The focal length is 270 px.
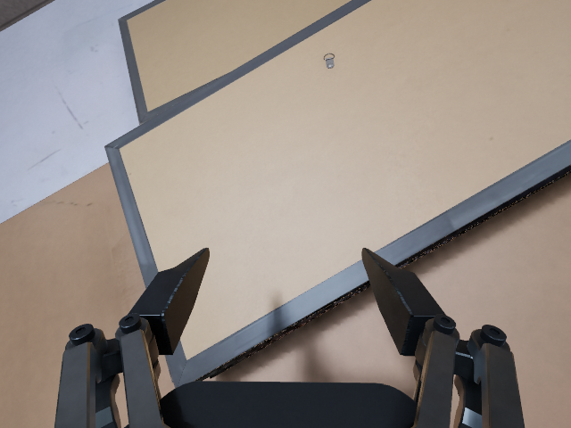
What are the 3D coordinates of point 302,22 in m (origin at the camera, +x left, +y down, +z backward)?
(-0.028, -0.313, -0.438)

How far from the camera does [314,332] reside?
0.322 metres

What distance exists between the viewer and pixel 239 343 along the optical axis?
23.6 cm

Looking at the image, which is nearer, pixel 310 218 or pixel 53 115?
pixel 310 218

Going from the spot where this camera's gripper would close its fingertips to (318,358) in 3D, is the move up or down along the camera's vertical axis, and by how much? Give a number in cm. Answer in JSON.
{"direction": "down", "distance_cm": 15.0}

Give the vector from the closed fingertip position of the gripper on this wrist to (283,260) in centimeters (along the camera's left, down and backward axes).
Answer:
(0.2, 2.5, -9.3)

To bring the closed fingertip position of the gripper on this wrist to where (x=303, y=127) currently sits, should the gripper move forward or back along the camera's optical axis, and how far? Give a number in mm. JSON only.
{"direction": "forward", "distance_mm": 136}

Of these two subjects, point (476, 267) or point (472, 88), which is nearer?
point (472, 88)

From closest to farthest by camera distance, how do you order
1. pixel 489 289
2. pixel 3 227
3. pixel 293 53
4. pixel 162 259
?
pixel 162 259
pixel 489 289
pixel 293 53
pixel 3 227

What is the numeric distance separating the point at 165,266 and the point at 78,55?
624 millimetres

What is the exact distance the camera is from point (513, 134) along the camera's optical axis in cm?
24.7

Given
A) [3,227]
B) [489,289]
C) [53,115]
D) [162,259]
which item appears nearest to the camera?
[162,259]

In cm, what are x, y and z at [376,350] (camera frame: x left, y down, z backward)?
(-10.3, 15.5, -30.3)

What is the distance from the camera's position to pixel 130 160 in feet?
1.080

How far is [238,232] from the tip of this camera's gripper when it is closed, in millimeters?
121

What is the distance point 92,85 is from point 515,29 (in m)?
0.703

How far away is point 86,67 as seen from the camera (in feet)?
1.898

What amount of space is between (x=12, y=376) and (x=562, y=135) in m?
0.719

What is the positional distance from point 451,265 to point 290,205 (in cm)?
20.9

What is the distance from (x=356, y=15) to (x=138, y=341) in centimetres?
40.3

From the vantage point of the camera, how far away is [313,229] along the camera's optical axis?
256 millimetres

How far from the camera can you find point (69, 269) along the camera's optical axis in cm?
41.9

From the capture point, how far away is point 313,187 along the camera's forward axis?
0.884ft

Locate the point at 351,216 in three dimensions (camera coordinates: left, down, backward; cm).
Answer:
(-6.2, 0.2, -25.3)

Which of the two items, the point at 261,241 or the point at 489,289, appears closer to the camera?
the point at 261,241

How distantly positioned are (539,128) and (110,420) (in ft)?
1.166

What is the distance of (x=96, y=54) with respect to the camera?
0.586 m
